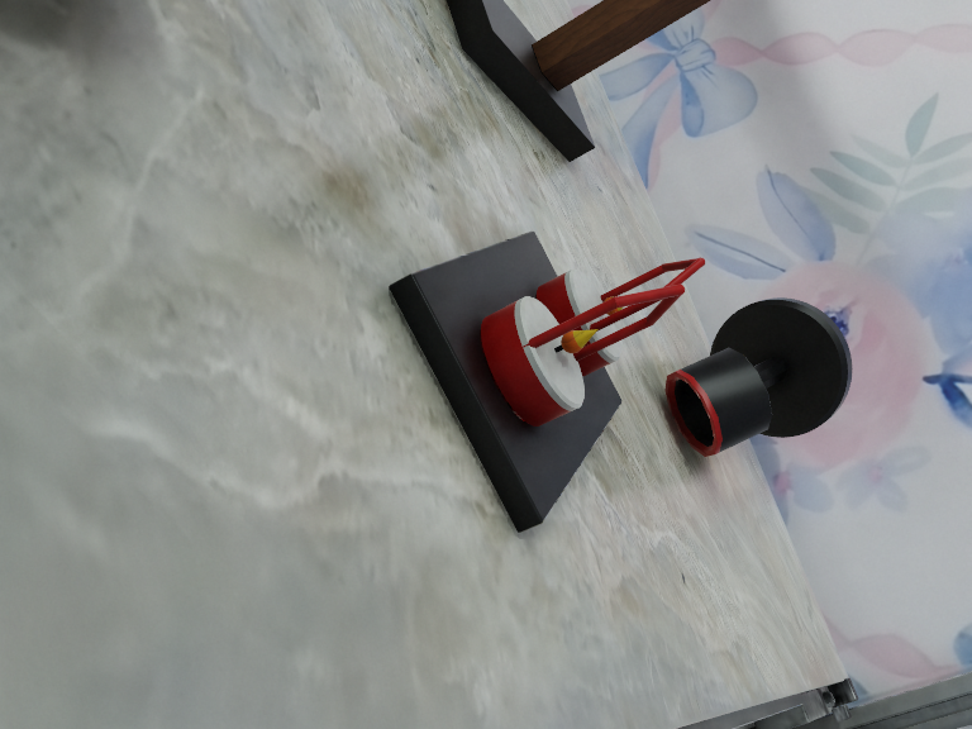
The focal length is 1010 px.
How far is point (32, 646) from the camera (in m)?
0.136
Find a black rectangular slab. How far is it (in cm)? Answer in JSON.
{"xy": [501, 448], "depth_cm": 28.4}
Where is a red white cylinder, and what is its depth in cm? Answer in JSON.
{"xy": [524, 376], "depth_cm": 29.4}
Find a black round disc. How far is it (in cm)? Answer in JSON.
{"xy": [789, 366], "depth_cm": 62.6}
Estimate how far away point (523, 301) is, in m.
0.304
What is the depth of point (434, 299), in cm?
28.6
